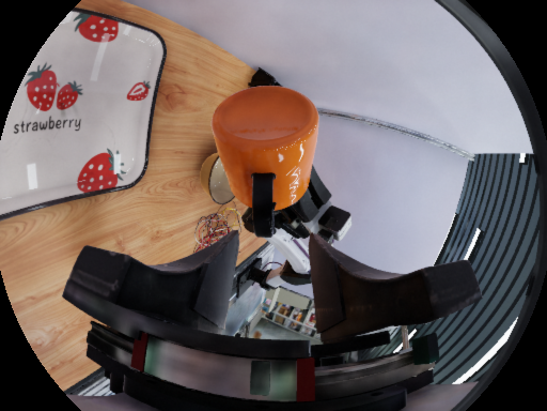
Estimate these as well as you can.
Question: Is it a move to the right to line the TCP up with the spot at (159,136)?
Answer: nope

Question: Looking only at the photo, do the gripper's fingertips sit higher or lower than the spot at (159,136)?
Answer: lower

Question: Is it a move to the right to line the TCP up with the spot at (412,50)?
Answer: yep

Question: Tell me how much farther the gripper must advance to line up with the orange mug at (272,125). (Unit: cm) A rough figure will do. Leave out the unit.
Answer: 4

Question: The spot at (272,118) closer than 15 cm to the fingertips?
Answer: yep

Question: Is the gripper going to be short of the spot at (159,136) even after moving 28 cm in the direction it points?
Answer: nope

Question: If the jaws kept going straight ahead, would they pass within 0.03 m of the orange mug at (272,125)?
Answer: nope

